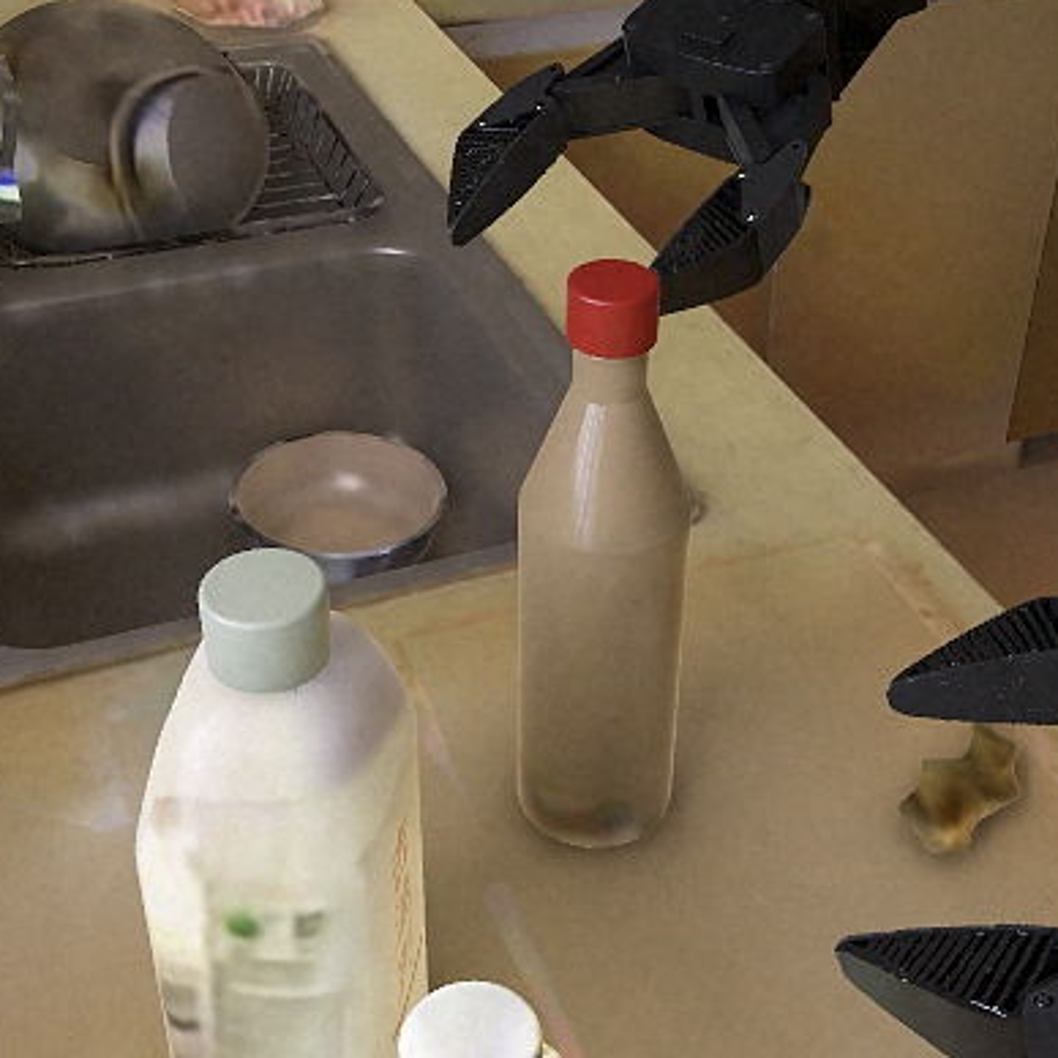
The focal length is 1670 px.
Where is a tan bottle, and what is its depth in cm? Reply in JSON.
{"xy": [593, 666], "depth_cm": 61.5}
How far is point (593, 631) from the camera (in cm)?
60.6
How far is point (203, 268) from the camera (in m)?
1.07
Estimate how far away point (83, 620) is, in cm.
103.2
